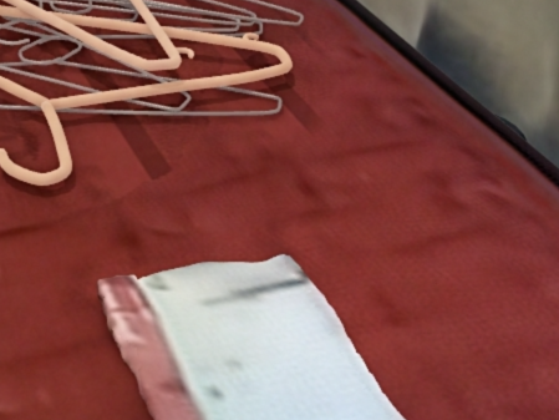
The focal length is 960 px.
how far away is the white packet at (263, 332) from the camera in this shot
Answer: 593 mm
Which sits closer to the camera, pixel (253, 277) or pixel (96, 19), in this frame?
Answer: pixel (253, 277)
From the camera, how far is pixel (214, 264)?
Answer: 642 mm
